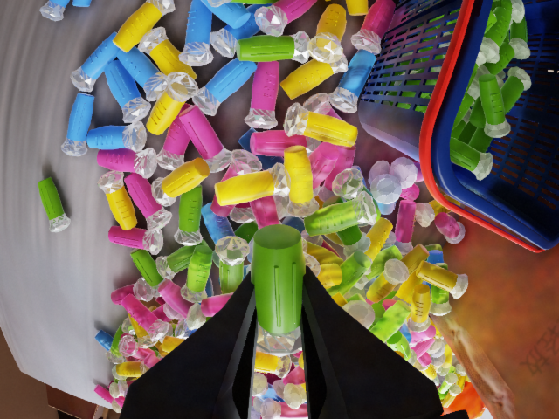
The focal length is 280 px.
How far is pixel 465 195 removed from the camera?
0.112 m

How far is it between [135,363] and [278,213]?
0.256 meters

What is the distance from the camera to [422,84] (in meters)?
0.128

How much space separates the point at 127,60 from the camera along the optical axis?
17.9 centimetres

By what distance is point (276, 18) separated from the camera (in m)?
0.163

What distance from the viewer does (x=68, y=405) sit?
77.8 centimetres

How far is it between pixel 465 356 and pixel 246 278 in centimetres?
25.8

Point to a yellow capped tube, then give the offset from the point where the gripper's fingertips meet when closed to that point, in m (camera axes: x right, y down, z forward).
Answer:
(156, 45), offset (-0.092, -0.153, 0.058)

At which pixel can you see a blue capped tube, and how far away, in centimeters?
[352, 82], 20.2 centimeters

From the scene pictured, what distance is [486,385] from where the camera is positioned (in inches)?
6.92

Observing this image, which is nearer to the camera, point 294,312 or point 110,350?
point 294,312

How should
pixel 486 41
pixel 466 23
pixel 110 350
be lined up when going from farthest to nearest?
pixel 110 350, pixel 486 41, pixel 466 23

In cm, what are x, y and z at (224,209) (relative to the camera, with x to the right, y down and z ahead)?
(-4.4, 0.0, 22.2)

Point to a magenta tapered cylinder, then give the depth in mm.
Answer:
(260,90), 200 mm

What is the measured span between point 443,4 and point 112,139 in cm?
25.4

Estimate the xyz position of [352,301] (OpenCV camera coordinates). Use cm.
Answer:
(5.4, 6.9, 19.9)

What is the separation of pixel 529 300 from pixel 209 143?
0.992 feet

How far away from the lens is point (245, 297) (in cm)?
8.9

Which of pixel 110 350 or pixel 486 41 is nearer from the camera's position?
pixel 486 41

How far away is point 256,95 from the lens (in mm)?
203
